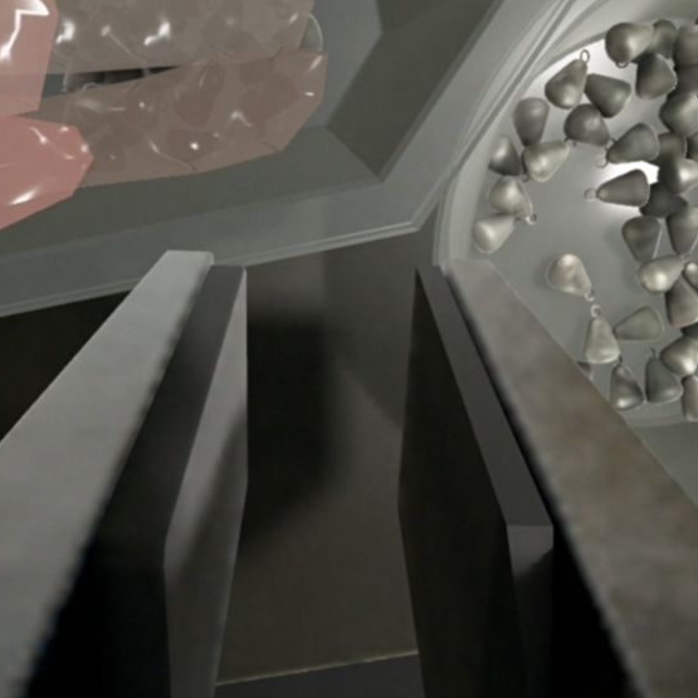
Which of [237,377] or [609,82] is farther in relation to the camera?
[609,82]

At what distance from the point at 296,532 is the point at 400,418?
0.043 meters

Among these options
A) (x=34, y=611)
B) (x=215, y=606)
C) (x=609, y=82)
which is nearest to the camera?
(x=34, y=611)

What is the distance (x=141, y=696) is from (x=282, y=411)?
18.0 cm

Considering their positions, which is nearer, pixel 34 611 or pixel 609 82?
pixel 34 611

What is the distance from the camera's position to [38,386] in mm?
214

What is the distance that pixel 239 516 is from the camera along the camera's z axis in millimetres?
72

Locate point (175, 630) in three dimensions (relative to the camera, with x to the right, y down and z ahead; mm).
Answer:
(-8, 13, 38)

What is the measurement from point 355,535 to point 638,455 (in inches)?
7.43

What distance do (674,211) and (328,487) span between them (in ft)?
0.361

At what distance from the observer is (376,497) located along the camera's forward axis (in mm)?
222

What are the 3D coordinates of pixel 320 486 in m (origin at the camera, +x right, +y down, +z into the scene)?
(-0.008, 0.037, 0.221)

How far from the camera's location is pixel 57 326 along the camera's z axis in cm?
21.0

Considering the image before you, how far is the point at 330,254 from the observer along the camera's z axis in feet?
0.682

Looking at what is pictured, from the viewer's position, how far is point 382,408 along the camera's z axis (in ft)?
0.711

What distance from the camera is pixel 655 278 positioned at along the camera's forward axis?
200 millimetres

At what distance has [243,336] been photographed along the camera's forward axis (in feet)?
0.231
